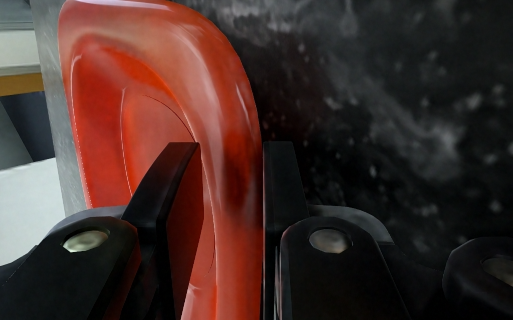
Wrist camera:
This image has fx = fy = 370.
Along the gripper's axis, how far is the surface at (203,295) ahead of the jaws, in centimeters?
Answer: 3.7 cm
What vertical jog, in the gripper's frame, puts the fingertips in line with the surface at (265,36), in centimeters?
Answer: up: 3.3 cm
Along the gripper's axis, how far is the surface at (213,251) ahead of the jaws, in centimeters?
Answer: 3.2 cm
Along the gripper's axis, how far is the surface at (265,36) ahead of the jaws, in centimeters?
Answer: 1.3 cm
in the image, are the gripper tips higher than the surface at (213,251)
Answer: yes
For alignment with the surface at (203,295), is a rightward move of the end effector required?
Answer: no
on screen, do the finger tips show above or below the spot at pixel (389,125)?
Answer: below
